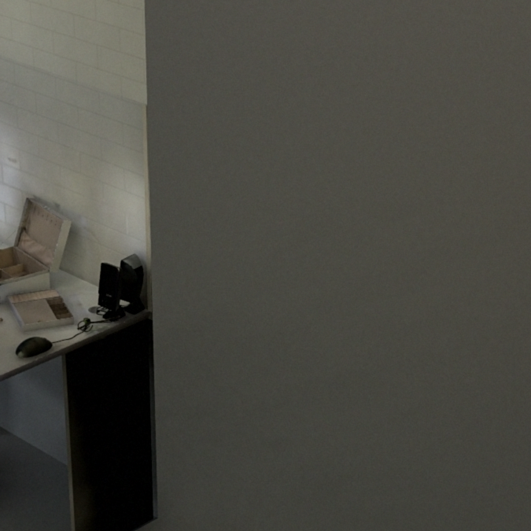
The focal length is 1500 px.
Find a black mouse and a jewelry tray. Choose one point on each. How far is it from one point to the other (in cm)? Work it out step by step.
Black mouse: pixel (35, 347), depth ≈ 421.6 cm
Jewelry tray: pixel (63, 314), depth ≈ 441.8 cm
Offset across the image ≈ 10.3 cm
Depth offset = 441.8 - 421.6 = 20.2 cm
Straight-line distance = √(offset across the image² + depth offset²) = √(10.3² + 20.2²) = 22.7 cm
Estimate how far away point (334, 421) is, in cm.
540.6
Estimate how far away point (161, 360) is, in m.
5.80
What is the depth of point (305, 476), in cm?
506.9
